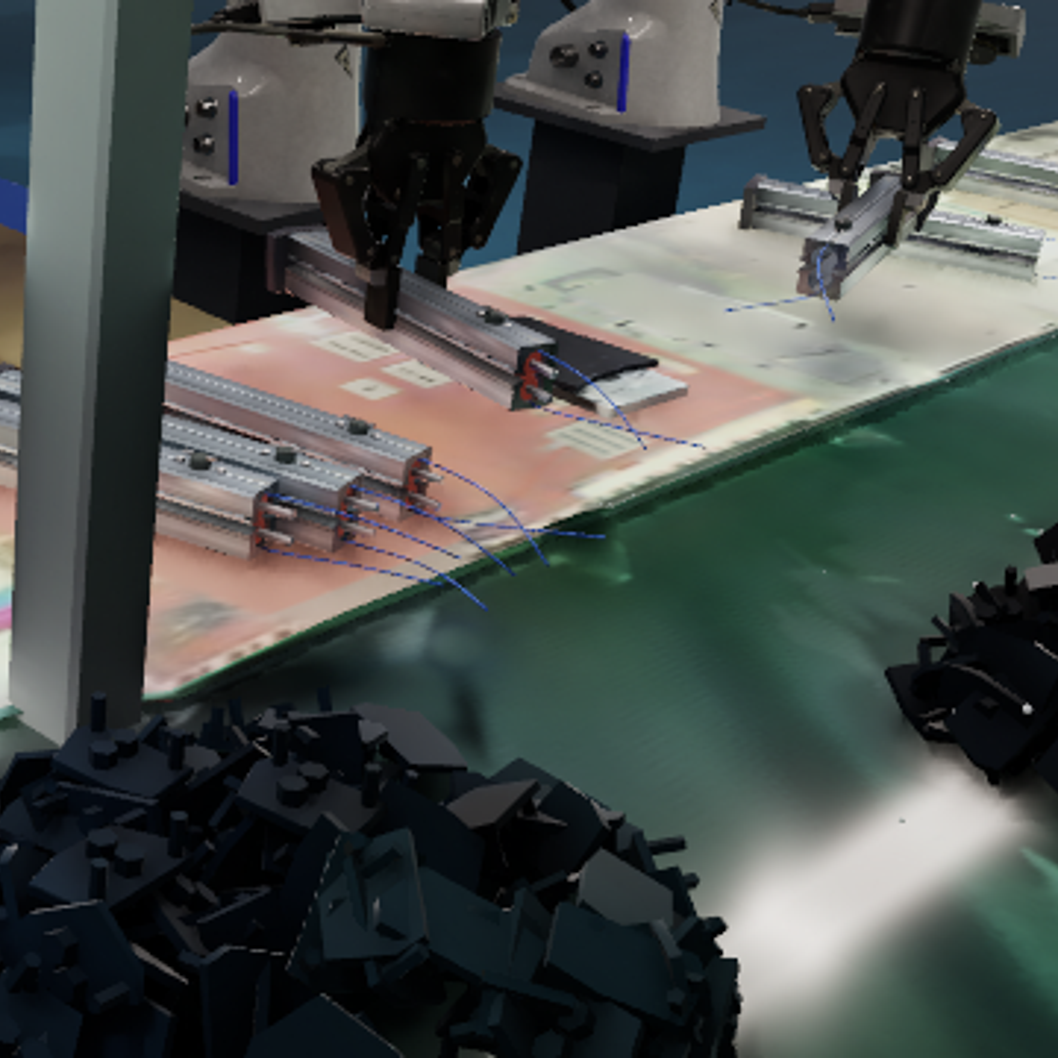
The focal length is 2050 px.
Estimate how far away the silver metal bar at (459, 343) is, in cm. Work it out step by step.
Physical size ≈ 4.4 cm
Endpoints: (443, 376), (478, 305)
Size in the image = √((478 − 443)² + (376 − 305)²) = 79 px
Depth = focal length × physical size / size in the image = 2050 × 4.4 / 79 = 114.2 cm
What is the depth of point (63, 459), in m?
0.828
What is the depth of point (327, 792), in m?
0.720
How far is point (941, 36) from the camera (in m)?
1.377
